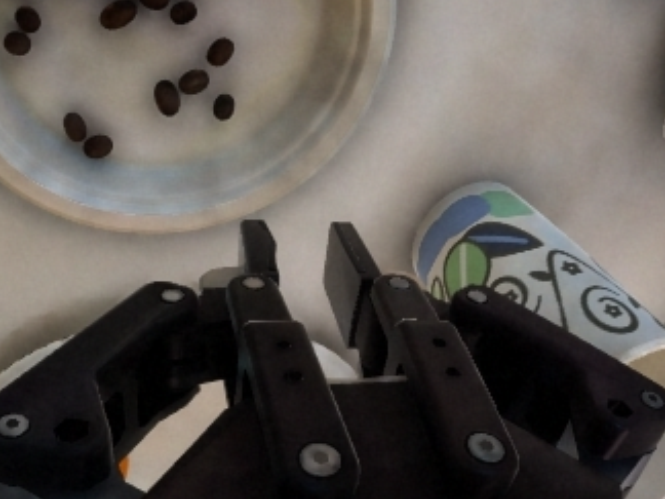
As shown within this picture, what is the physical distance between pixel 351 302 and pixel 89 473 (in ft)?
0.276

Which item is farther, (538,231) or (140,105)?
(538,231)

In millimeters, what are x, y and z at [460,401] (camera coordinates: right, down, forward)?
(22, 24, 92)

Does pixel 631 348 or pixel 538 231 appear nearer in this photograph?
pixel 631 348

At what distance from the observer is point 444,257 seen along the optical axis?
0.764 feet

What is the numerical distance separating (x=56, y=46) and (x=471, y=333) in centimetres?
14.9

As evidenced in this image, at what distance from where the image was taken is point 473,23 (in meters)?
0.204

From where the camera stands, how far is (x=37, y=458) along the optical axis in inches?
2.80

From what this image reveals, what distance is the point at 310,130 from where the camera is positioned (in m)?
0.196

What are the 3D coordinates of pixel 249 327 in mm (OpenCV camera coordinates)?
(-15, 14, 103)

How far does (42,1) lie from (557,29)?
0.195 m

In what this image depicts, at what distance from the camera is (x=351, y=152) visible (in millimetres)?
223

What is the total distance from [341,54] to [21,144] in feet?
0.366

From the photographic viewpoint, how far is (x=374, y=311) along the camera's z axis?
134mm

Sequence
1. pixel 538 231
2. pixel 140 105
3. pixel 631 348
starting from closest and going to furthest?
pixel 631 348
pixel 140 105
pixel 538 231

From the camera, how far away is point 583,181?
27.3cm

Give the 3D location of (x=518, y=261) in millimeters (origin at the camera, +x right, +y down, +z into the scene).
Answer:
(68, 4, 204)

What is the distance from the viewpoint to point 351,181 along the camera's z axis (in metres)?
0.232

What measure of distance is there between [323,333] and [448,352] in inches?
7.12

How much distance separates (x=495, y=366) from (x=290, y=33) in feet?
0.404

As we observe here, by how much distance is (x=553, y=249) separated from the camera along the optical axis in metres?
0.205

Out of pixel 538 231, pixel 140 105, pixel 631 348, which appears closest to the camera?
pixel 631 348
